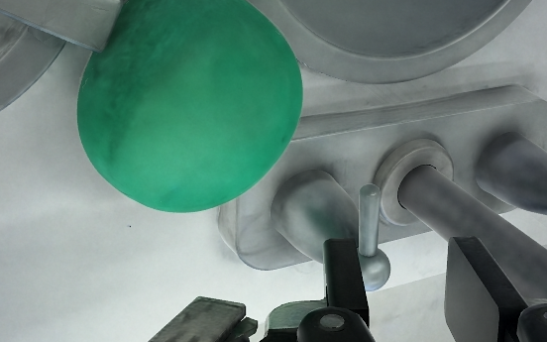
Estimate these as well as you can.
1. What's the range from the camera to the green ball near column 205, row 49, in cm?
18.9 centimetres
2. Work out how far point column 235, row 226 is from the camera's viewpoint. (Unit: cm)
26.6 centimetres
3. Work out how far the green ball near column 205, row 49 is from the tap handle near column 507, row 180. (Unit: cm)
16.2 centimetres
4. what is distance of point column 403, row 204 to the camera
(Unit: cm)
28.8 centimetres
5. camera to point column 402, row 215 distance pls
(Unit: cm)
29.4 centimetres
